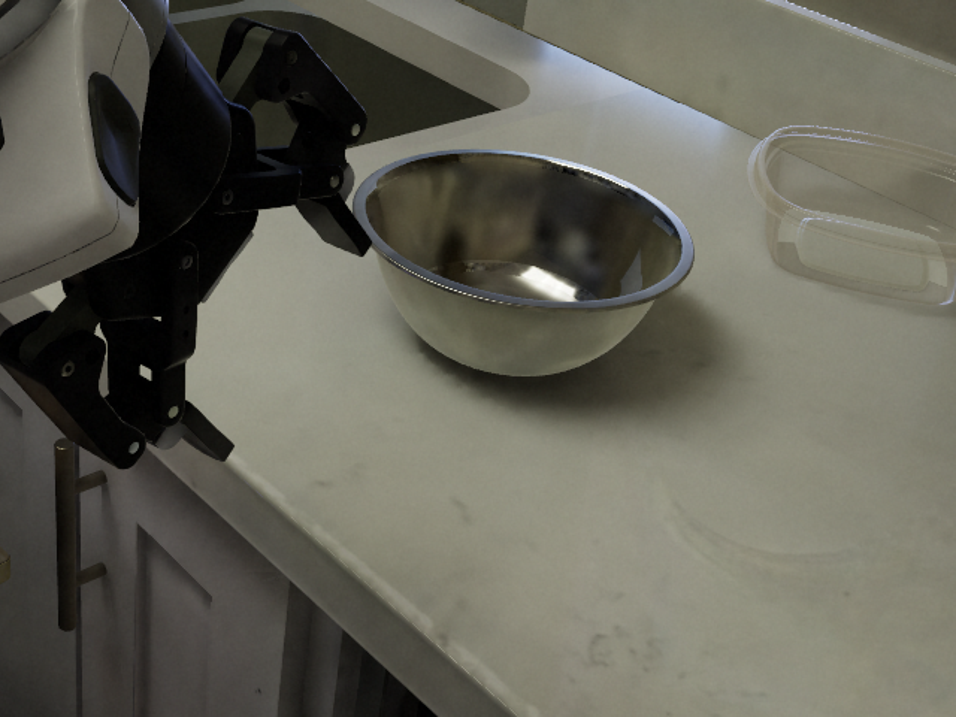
breadth of the silver bowl located at [489, 271]: 0.178 meters
dist the silver bowl located at [489, 271] to the clear container located at [895, 188]: 0.357 meters
the silver bowl located at [489, 271] distance from viewpoint: 0.907 meters
